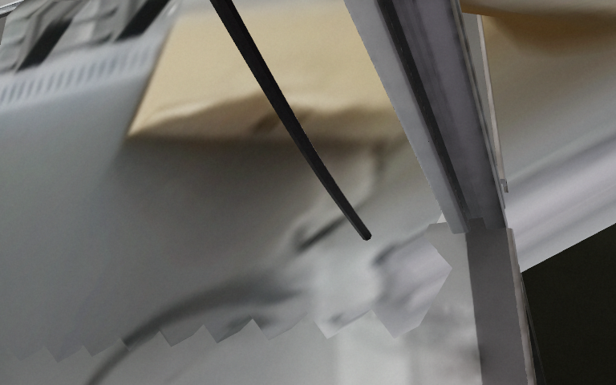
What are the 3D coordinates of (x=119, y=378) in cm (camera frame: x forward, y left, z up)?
(37.6, 11.9, -11.8)

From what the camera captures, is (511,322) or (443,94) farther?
(511,322)

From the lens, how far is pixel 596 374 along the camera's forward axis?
95.3 cm

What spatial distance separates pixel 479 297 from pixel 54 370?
28.1 centimetres

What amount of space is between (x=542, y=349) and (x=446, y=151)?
0.849 metres

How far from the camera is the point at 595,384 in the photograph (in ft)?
3.111

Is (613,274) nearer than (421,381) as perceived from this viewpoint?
No

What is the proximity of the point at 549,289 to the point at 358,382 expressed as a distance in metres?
0.819

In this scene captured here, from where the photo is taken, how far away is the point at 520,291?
0.311m

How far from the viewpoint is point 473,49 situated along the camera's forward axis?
0.380m

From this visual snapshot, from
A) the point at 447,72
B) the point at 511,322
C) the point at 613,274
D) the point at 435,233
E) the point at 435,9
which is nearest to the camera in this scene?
the point at 435,9

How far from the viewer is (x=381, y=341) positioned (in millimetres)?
324

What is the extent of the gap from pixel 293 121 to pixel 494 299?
0.156m

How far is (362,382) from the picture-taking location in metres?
0.318

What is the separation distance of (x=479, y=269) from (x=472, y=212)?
32 millimetres

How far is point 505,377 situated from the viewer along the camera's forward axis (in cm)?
29.3

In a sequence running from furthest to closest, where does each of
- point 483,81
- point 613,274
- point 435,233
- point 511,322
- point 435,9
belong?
1. point 613,274
2. point 483,81
3. point 435,233
4. point 511,322
5. point 435,9

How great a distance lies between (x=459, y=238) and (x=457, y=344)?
5.8 cm

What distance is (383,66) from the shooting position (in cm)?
20.1

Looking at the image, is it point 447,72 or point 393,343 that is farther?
point 393,343

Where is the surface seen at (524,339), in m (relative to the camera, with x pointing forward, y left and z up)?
(0.300, -0.109, -0.074)

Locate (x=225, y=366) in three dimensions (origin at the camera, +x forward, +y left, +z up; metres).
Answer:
(0.352, 0.049, -0.103)

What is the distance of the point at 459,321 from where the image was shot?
313mm
